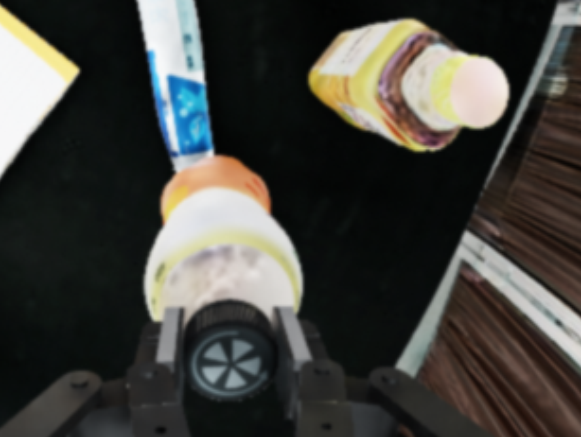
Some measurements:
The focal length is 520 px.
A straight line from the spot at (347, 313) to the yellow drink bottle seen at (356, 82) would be 24 cm long.
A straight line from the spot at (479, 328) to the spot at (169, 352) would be 84 cm long.
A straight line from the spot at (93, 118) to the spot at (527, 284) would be 68 cm long.
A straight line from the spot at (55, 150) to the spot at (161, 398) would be 30 cm long.
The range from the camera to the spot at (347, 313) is 45 cm.
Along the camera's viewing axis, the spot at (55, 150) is 37 cm out.
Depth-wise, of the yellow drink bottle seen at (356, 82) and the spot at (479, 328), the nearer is the yellow drink bottle seen at (356, 82).
